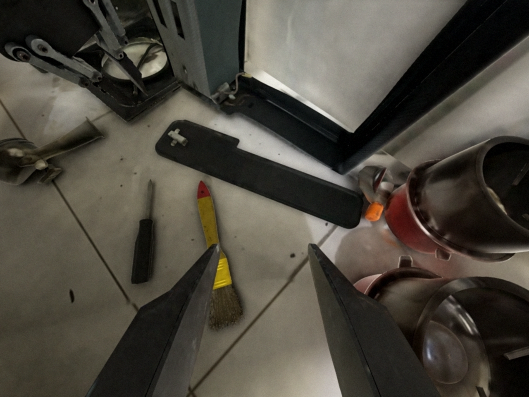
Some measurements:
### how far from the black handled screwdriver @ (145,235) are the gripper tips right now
21cm

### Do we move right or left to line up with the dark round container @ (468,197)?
Right

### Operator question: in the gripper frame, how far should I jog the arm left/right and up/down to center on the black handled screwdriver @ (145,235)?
Left by 15cm / down by 9cm

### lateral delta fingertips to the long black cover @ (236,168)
Left by 4cm

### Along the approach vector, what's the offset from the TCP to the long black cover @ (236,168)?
20cm

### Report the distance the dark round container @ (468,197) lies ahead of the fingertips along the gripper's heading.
8cm

